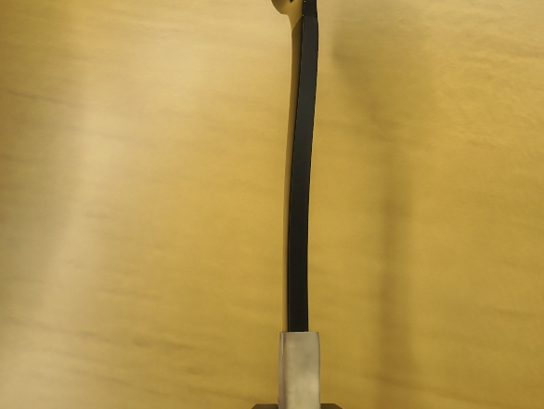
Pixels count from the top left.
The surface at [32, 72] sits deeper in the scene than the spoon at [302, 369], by 8.8 cm.
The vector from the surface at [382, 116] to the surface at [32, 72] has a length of 9.9 cm.
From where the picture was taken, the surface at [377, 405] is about 14.9 cm away.
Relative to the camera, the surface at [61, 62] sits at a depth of 18.1 cm.
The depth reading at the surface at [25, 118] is 17.6 cm.
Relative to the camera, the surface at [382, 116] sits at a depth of 17.2 cm.
